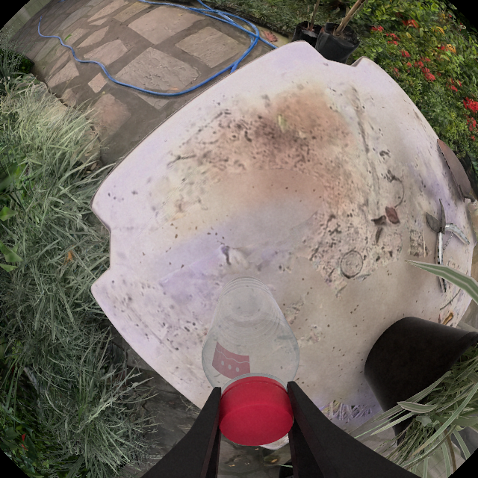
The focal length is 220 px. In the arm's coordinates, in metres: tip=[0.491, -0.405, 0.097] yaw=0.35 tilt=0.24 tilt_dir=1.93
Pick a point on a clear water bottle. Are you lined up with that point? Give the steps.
Clear water bottle: pixel (248, 307)
Spot straight below the gripper: (245, 296)
Error right in the picture ≈ -0.001 m
Error up in the picture ≈ 0.028 m (measured parallel to the ground, though from here the point appears below the landing spot)
Picture right, in the arm's axes = (cos(yaw), sin(yaw)) = (cos(0.35), sin(0.35)) = (0.939, 0.343)
Picture up, in the arm's axes = (-sin(yaw), cos(yaw)) = (-0.343, 0.939)
Move = error right × picture right + error up × picture up = -0.001 × (0.939, 0.343) + 0.028 × (-0.343, 0.939) = (-0.011, 0.026) m
Target = tip + move = (0.491, -0.405) + (-0.011, 0.026) = (0.480, -0.379) m
Length of the move = √((-0.011)² + 0.026²) = 0.028 m
Lined up (within 0.02 m)? 0.028 ≥ 0.02, so no
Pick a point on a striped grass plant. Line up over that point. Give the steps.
Striped grass plant: pixel (424, 365)
Spot straight below the gripper: (245, 296)
Error right in the picture ≈ 0.214 m
Error up in the picture ≈ -0.080 m
Picture right, in the arm's axes = (cos(yaw), sin(yaw)) = (cos(0.35), sin(0.35)) = (0.939, 0.343)
Picture up, in the arm's axes = (-sin(yaw), cos(yaw)) = (-0.343, 0.939)
Move = error right × picture right + error up × picture up = 0.214 × (0.939, 0.343) + (-0.080) × (-0.343, 0.939) = (0.228, -0.002) m
Target = tip + move = (0.491, -0.405) + (0.228, -0.002) = (0.719, -0.407) m
Length of the move = √(0.228² + (-0.002)²) = 0.228 m
Lined up to begin with (within 0.02 m)? 0.228 ≥ 0.02, so no
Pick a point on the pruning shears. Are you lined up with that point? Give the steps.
Pruning shears: pixel (434, 222)
Spot straight below the gripper: (245, 296)
Error right in the picture ≈ 0.338 m
Error up in the picture ≈ 0.097 m
Picture right, in the arm's axes = (cos(yaw), sin(yaw)) = (cos(0.35), sin(0.35)) = (0.939, 0.343)
Picture up, in the arm's axes = (-sin(yaw), cos(yaw)) = (-0.343, 0.939)
Move = error right × picture right + error up × picture up = 0.338 × (0.939, 0.343) + 0.097 × (-0.343, 0.939) = (0.284, 0.207) m
Target = tip + move = (0.491, -0.405) + (0.284, 0.207) = (0.775, -0.198) m
Length of the move = √(0.284² + 0.207²) = 0.351 m
Lined up (within 0.02 m)? 0.351 ≥ 0.02, so no
